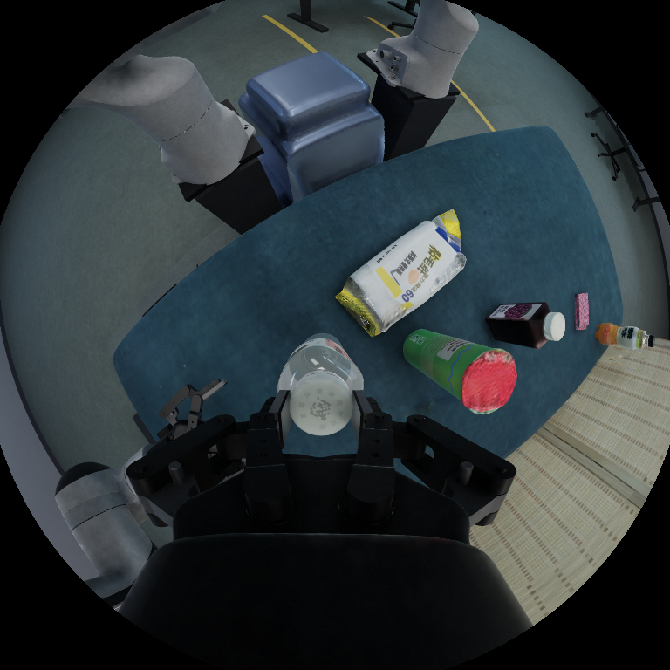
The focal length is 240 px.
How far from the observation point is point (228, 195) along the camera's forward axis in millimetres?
404

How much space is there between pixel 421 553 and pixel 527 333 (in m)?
0.391

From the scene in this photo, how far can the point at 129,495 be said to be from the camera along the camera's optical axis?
186mm

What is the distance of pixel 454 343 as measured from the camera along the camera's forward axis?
0.260 metres

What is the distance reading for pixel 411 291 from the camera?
344 millimetres

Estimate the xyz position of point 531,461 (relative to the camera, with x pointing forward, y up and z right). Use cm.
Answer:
(48.1, -37.2, 58.1)

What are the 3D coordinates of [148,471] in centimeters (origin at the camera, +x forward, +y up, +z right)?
(5.4, -4.5, -6.1)

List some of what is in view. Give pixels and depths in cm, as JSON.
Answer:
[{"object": "dark purple grape juice bottle", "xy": [525, 324], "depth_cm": 28.2}, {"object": "orange drink bottle", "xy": [608, 338], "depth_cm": 36.5}, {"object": "green chip can", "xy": [439, 357], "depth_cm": 26.5}]

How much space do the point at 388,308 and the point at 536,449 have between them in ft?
2.208

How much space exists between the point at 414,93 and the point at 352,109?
0.148m

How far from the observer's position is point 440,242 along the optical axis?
332mm

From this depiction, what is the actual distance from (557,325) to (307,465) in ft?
1.203

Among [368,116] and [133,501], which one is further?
[368,116]

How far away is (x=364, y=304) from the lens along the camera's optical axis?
36.4 cm

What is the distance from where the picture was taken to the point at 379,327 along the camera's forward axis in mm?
362

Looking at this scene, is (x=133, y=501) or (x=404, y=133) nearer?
(x=133, y=501)

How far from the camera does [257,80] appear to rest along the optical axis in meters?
0.288

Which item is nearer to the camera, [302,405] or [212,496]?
[212,496]
